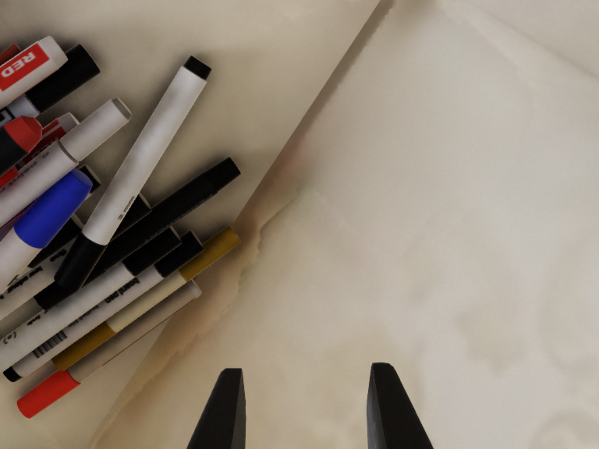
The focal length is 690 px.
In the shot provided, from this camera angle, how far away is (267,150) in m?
0.418

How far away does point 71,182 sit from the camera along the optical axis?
329 mm

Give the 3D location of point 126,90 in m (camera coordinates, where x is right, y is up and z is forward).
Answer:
(-0.087, 0.067, 0.348)

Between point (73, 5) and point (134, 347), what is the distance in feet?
0.785

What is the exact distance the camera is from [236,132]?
15.67 inches

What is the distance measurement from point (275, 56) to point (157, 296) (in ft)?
0.536

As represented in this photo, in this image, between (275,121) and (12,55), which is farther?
(275,121)

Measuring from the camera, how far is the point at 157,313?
1.441 feet

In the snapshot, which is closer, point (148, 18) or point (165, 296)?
point (148, 18)

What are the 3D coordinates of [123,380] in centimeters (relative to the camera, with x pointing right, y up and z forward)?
(-12.2, -10.8, 48.1)

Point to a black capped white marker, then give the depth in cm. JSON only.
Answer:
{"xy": [184, 94], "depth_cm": 34.8}

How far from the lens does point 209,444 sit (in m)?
0.097

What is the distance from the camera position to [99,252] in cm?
36.4

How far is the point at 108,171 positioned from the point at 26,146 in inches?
2.84

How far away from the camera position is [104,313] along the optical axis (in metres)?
0.413

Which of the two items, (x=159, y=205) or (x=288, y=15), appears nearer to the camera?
(x=288, y=15)

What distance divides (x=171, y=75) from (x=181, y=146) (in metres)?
0.045

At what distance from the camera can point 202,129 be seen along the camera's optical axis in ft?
1.264
